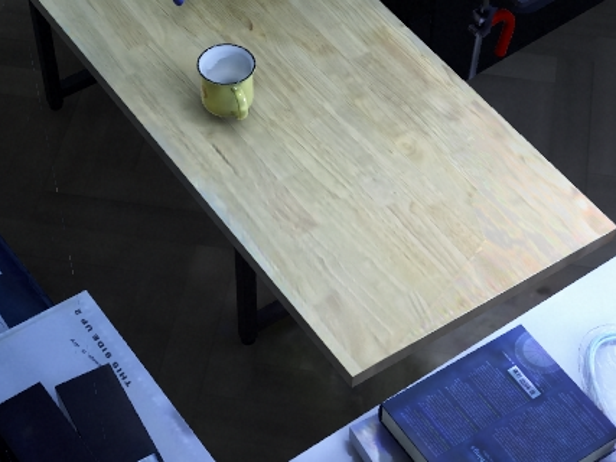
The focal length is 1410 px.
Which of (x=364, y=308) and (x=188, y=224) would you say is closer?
(x=364, y=308)

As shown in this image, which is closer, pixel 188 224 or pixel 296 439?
pixel 296 439

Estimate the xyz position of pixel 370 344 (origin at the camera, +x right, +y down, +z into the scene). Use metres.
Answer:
(0.091, 0.165, 2.055)

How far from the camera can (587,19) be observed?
3.524 metres

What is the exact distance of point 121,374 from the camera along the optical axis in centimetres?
217.6

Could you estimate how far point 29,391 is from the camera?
197.6cm

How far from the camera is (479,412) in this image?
1.852 m

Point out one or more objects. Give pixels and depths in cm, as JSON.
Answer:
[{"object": "yellow mug", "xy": [231, 100], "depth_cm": 230.3}]

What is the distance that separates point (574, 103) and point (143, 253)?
1091 millimetres

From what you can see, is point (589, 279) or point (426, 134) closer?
point (589, 279)

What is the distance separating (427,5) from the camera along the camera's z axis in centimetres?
281.6

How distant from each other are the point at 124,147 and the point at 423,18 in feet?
2.620

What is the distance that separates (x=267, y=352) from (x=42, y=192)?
26.13 inches

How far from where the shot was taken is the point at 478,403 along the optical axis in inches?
73.26

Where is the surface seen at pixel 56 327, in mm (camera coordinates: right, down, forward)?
(-397, 152, 2232)

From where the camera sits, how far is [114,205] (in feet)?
10.220

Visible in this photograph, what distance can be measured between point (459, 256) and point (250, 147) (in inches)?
15.54

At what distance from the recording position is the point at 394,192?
224.4 cm
